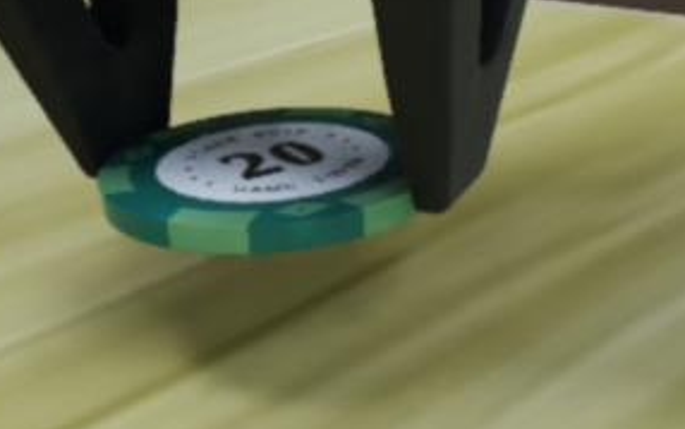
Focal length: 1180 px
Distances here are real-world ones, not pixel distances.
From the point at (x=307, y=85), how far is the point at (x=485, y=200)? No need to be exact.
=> ~8 centimeters.
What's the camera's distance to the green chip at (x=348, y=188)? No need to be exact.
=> ~13 centimeters.
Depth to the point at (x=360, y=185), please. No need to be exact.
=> ~13 centimeters.
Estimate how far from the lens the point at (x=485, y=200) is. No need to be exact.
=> ~19 centimeters.
